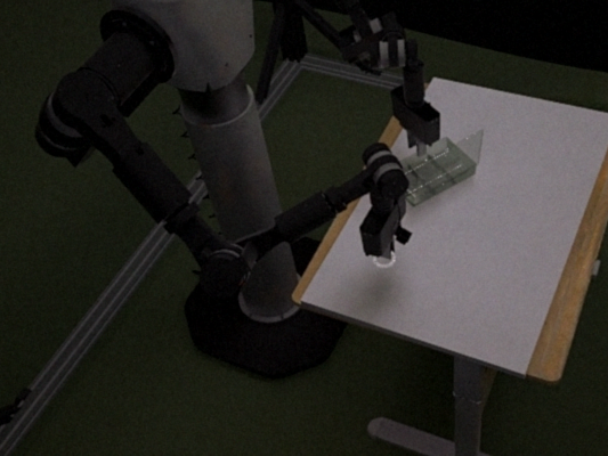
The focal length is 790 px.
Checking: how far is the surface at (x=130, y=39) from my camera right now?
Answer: That's 5 feet.
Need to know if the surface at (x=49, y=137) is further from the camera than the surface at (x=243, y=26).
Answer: No.
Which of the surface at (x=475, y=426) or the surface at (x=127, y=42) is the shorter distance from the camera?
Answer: Pretty sure it's the surface at (x=127, y=42).
